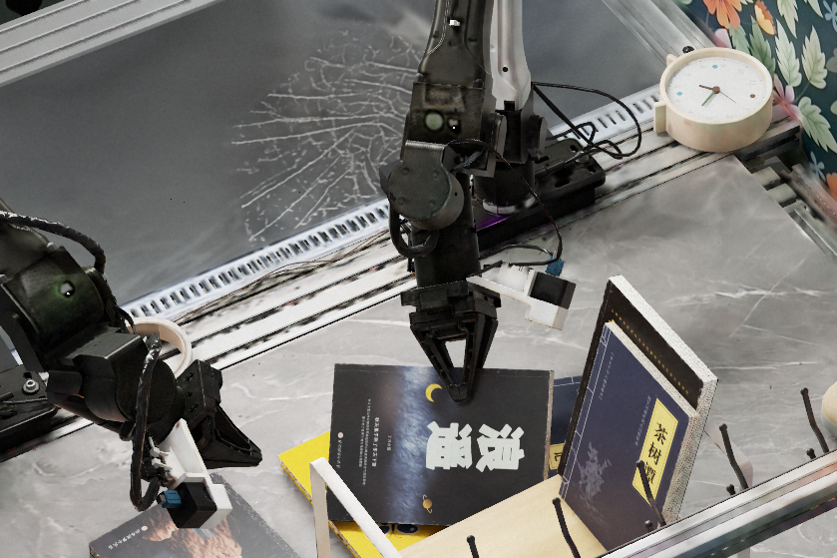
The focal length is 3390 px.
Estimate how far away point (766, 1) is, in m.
3.48
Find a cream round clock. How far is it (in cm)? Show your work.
Location: (717, 91)
Edges: (660, 99), (771, 99)
Apparent size = 771 - 660 = 111 px
Physical size ≈ 11.4 cm
Depth = focal length · physical size / apparent size = 3390 · 11.4 / 111 = 348.2 cm
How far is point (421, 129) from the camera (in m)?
3.09
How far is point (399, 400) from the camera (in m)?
3.10
